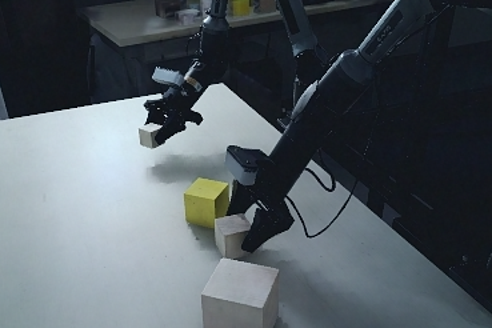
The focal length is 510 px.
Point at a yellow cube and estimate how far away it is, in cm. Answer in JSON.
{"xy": [208, 199], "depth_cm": 86.0}
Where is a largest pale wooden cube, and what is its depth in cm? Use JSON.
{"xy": [247, 291], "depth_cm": 63.2}
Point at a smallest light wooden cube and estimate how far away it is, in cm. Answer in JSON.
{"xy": [148, 142], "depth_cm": 108.2}
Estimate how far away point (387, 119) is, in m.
1.196
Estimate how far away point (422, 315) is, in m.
0.689
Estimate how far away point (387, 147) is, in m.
1.129
